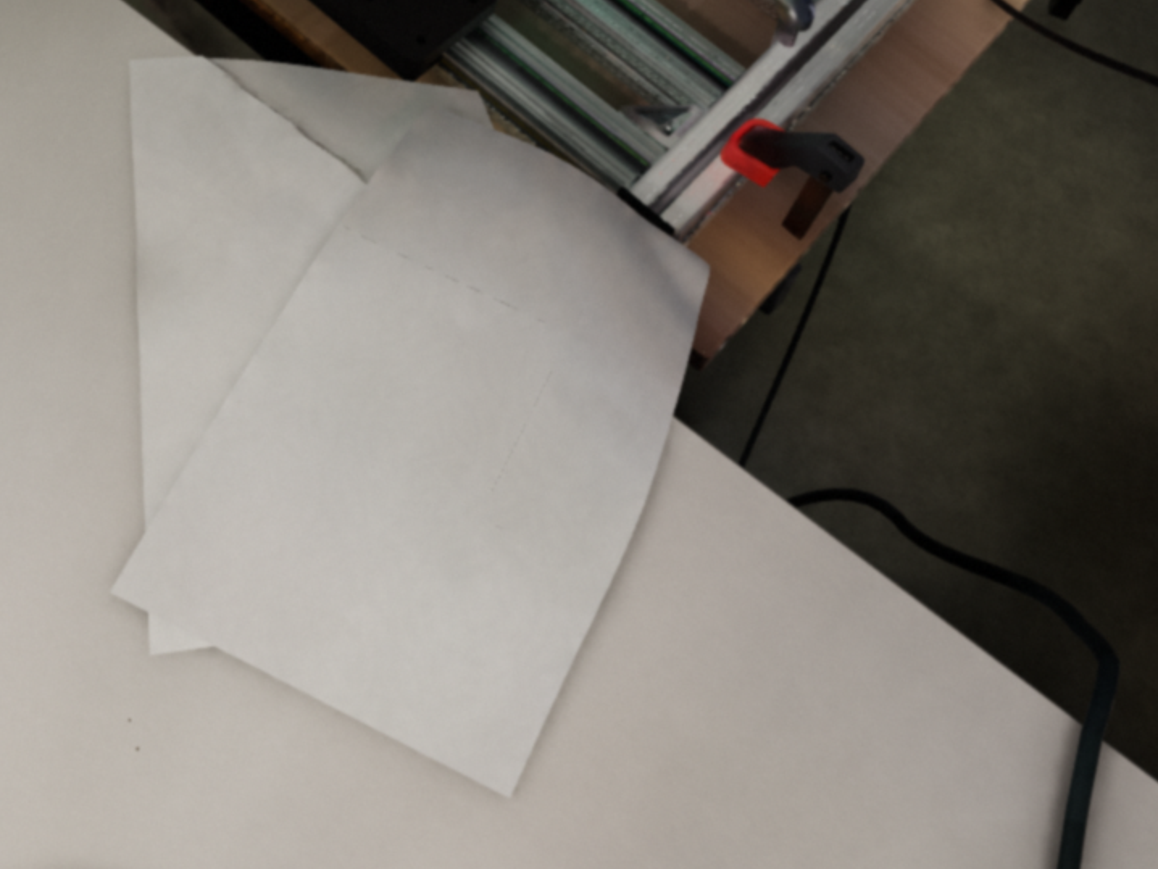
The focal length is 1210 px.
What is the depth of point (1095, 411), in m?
1.522
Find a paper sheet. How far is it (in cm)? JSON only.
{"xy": [378, 594], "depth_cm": 48.6}
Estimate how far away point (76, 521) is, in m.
0.488
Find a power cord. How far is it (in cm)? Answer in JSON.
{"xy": [1108, 679], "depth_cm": 50.2}
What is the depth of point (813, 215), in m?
0.667
